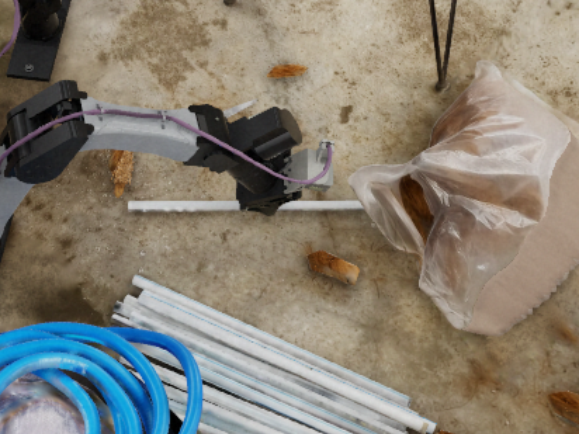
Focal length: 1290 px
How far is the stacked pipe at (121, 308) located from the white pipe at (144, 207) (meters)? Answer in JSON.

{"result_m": 0.18}

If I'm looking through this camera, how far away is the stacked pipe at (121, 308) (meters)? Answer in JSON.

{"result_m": 1.98}

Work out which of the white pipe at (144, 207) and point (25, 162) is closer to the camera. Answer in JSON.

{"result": "point (25, 162)"}

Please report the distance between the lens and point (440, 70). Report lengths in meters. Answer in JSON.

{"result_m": 2.13}

